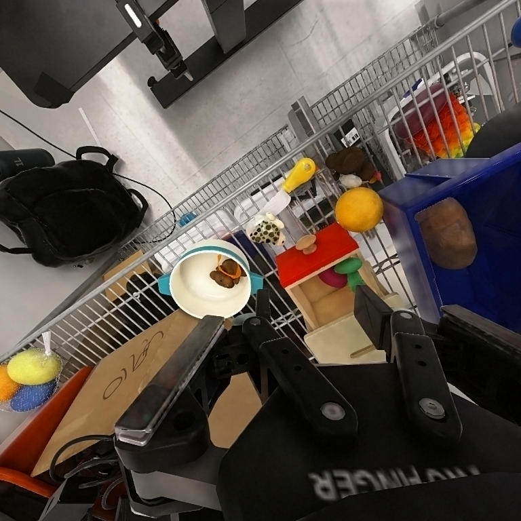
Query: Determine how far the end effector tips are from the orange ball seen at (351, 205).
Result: 23.9 centimetres.
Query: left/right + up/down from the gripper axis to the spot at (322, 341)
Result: 6.2 centimetres to the right, 16.1 centimetres down.
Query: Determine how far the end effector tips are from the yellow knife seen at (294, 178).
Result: 25.7 centimetres.
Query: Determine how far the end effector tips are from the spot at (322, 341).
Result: 25.5 centimetres.
